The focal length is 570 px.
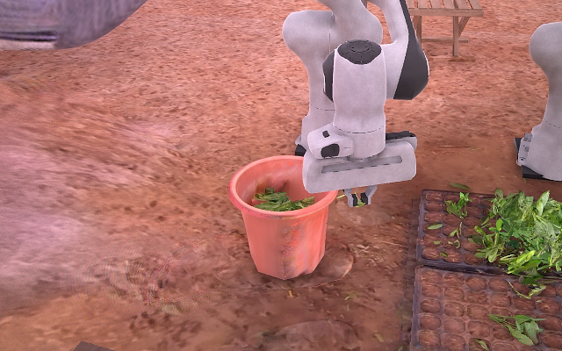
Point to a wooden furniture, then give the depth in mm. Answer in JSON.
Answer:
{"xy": [421, 10], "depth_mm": 2101}

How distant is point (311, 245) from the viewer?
1.156 metres

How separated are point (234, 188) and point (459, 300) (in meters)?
0.487

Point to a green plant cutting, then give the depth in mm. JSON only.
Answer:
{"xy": [454, 210], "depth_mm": 1311}

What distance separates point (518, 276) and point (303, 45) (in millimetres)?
744

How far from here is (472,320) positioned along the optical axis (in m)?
1.041

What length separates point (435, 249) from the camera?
3.989 feet

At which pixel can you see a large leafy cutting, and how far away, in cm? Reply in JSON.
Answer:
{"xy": [548, 230], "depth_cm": 111.1}

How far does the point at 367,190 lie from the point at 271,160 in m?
0.268

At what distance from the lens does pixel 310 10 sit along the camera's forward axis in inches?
57.21

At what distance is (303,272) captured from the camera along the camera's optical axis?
1194mm

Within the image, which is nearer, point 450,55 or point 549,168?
point 549,168

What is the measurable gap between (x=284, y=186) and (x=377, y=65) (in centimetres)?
44.9

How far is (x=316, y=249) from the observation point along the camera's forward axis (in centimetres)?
118.3

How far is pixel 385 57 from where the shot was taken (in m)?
0.972

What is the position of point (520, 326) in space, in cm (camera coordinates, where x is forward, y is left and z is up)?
(100.9, -42.2, -26.7)

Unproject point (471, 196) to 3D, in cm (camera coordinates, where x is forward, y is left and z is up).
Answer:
(136.8, -45.6, -4.9)

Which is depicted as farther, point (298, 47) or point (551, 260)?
point (298, 47)

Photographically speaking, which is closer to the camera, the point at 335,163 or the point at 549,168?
the point at 335,163

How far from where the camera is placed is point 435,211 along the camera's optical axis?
132.8 cm
